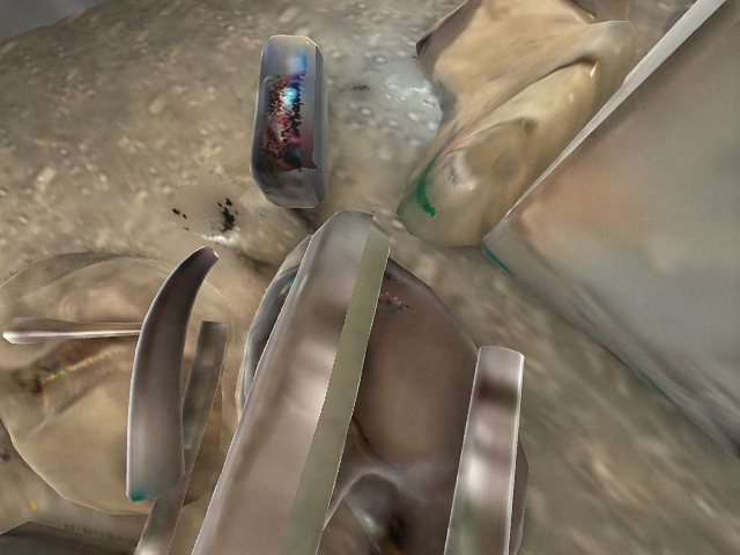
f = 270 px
Of the two, the long thin rod at [26, 328] and the curved metal strip at [156, 398], the one nearest the camera is the curved metal strip.
The long thin rod at [26, 328] and the curved metal strip at [156, 398] are 0.104 m apart.
Measured from the camera, point [150, 276] is 0.148 m away.
From point [83, 465] to point [702, 175] it is 0.233 m.
For point [83, 465] versus point [702, 175], closer to the camera is point [702, 175].
Point [88, 305] sits 0.131 m from the camera.
The range from the camera to point [330, 371] is 0.071 m.
